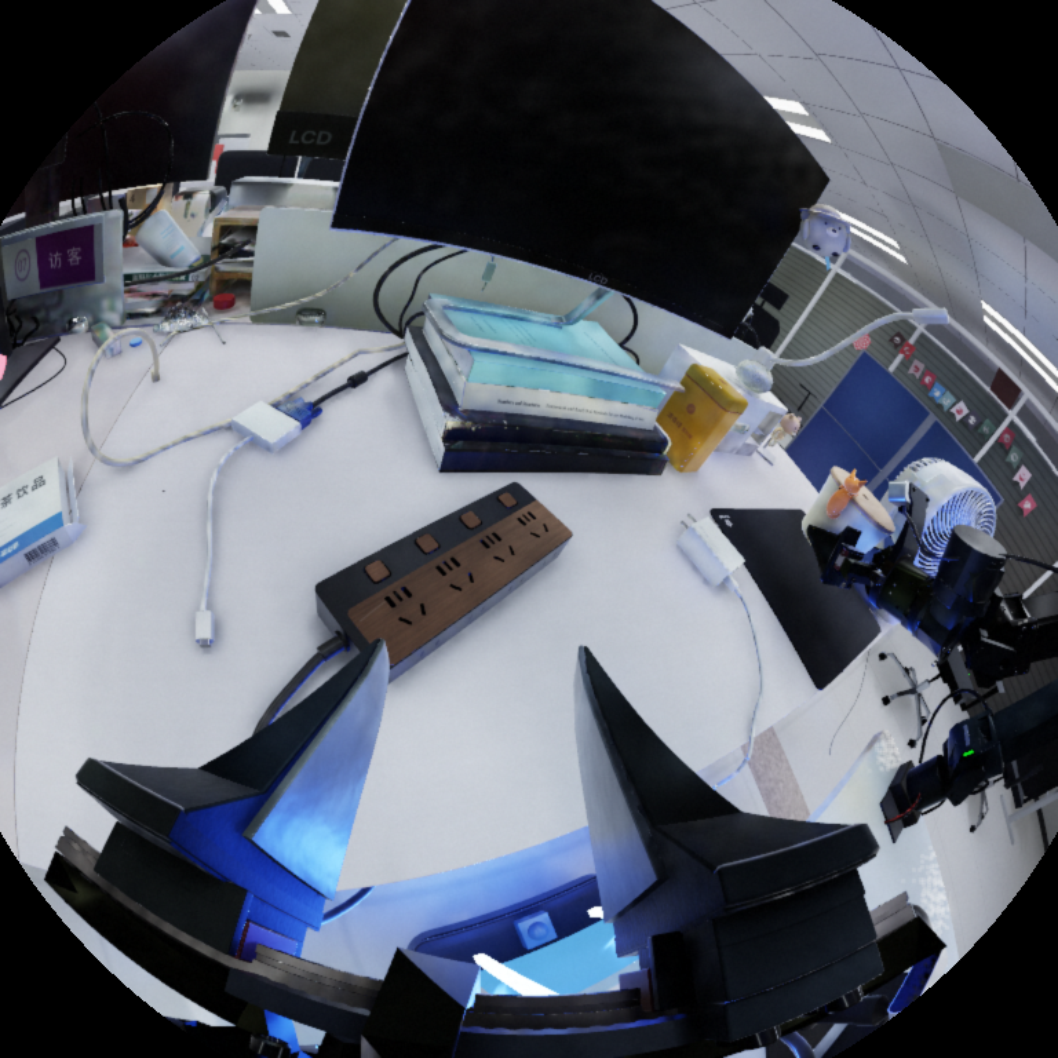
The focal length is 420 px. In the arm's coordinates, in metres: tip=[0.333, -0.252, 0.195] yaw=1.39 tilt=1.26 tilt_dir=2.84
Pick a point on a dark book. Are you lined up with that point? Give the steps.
Dark book: pixel (628, 463)
Going straight down, the gripper lands at: (410, 756)
Offset right in the image ≈ 0.183 m
Offset up in the image ≈ 0.332 m
Image right, in the arm's axes = (cos(yaw), sin(yaw)) = (cos(1.39), sin(1.39)) = (0.180, 0.984)
Image up, in the arm's axes = (-sin(yaw), cos(yaw)) = (-0.984, 0.180)
Move = offset right × image right + offset up × image up = 0.183 × (0.180, 0.984) + 0.332 × (-0.984, 0.180) = (-0.294, 0.240) m
New position = tip + move = (0.333, -0.252) + (-0.294, 0.240) = (0.039, -0.012) m
Distance to move = √((-0.294)² + 0.240²) = 0.380 m
Lined up (within 0.02 m)? 0.380 ≥ 0.02, so no
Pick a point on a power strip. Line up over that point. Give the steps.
Power strip: pixel (416, 615)
Going straight down, the gripper lands at: (410, 756)
Offset right in the image ≈ -0.012 m
Offset up in the image ≈ 0.077 m
Image right, in the arm's axes = (cos(yaw), sin(yaw)) = (cos(1.39), sin(1.39)) = (0.180, 0.984)
Image up, in the arm's axes = (-sin(yaw), cos(yaw)) = (-0.984, 0.180)
Move = offset right × image right + offset up × image up = -0.012 × (0.180, 0.984) + 0.077 × (-0.984, 0.180) = (-0.078, 0.002) m
New position = tip + move = (0.333, -0.252) + (-0.078, 0.002) = (0.255, -0.250) m
Distance to move = √((-0.078)² + 0.002²) = 0.078 m
Lined up before moving (within 0.02 m)? 0.078 ≥ 0.02, so no
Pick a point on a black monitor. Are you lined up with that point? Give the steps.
Black monitor: pixel (613, 153)
Going straight down, the gripper lands at: (410, 756)
Offset right in the image ≈ 0.025 m
Offset up in the image ≈ 0.375 m
Image right, in the arm's axes = (cos(yaw), sin(yaw)) = (cos(1.39), sin(1.39)) = (0.180, 0.984)
Image up, in the arm's axes = (-sin(yaw), cos(yaw)) = (-0.984, 0.180)
Move = offset right × image right + offset up × image up = 0.025 × (0.180, 0.984) + 0.375 × (-0.984, 0.180) = (-0.364, 0.092) m
New position = tip + move = (0.333, -0.252) + (-0.364, 0.092) = (-0.031, -0.160) m
Distance to move = √((-0.364)² + 0.092²) = 0.375 m
Lined up (within 0.02 m)? 0.375 ≥ 0.02, so no
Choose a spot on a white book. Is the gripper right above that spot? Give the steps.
White book: pixel (496, 394)
Going straight down, the gripper lands at: (410, 756)
Offset right in the image ≈ 0.010 m
Offset up in the image ≈ 0.296 m
Image right, in the arm's axes = (cos(yaw), sin(yaw)) = (cos(1.39), sin(1.39)) = (0.180, 0.984)
Image up, in the arm's axes = (-sin(yaw), cos(yaw)) = (-0.984, 0.180)
Move = offset right × image right + offset up × image up = 0.010 × (0.180, 0.984) + 0.296 × (-0.984, 0.180) = (-0.289, 0.063) m
New position = tip + move = (0.333, -0.252) + (-0.289, 0.063) = (0.044, -0.189) m
Distance to move = √((-0.289)² + 0.063²) = 0.296 m
Lined up (within 0.02 m)? 0.296 ≥ 0.02, so no
